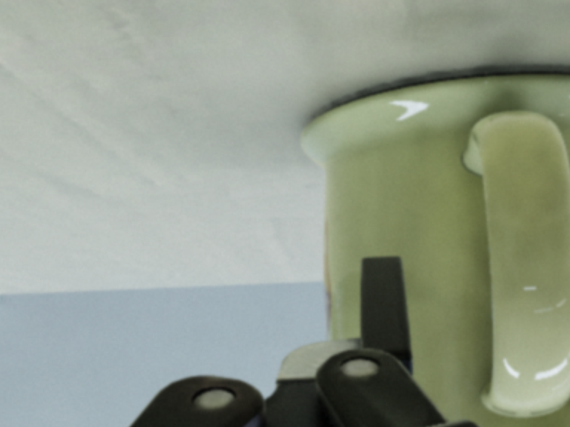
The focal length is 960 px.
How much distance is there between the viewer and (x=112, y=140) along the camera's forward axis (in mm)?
253

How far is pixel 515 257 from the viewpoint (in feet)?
0.532

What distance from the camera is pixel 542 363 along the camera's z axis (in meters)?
0.165

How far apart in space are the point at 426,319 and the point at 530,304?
1.60 inches

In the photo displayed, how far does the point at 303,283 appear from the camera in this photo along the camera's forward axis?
5.199 ft

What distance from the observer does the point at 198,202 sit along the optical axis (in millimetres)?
336

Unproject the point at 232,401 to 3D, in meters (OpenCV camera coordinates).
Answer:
(-0.006, 0.023, 0.118)

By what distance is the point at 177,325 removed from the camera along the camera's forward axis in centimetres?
159.1

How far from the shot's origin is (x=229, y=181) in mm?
304

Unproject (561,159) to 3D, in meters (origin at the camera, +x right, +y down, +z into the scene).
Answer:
(0.049, -0.010, 0.167)

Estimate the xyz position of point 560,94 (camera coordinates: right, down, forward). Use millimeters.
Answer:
(58, -25, 200)

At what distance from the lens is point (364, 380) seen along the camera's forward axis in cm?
11.9

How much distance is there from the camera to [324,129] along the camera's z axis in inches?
8.92

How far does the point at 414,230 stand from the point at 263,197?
5.18 inches

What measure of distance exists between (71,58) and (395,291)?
0.274ft
